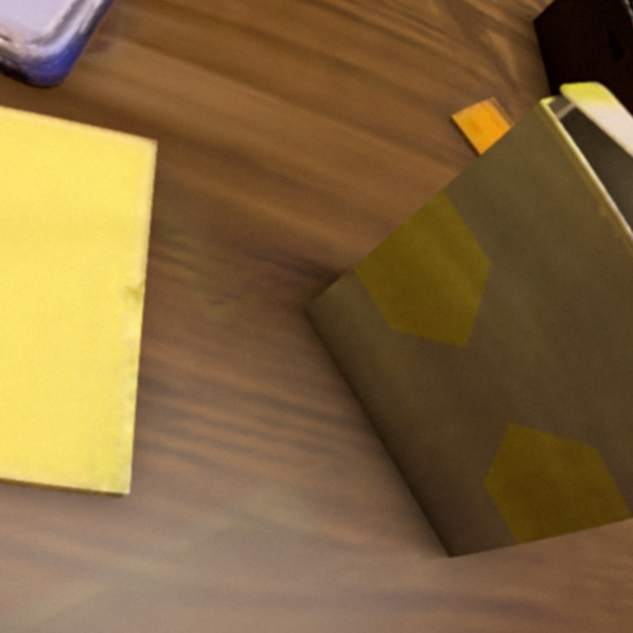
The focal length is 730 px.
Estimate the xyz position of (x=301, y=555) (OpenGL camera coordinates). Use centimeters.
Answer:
(-0.2, -4.8, -14.1)

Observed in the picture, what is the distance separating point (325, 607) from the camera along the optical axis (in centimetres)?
13.9

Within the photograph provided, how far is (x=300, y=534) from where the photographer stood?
5.60 inches

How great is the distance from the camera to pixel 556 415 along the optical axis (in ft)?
0.397

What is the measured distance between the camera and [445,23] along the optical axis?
9.52 inches

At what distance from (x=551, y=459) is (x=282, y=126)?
107 millimetres

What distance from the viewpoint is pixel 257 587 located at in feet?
0.438

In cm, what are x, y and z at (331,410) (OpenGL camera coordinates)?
(0.3, -2.0, -15.7)

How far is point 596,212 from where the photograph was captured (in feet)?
0.333

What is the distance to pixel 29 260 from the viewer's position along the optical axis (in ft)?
0.423

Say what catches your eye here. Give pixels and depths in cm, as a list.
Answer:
- small open carton (552, 359): 11.7 cm

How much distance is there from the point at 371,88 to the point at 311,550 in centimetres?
13.2

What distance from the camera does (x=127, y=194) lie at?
14.5 cm

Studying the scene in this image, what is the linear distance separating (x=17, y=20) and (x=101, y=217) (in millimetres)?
50

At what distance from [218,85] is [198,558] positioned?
11.5 cm
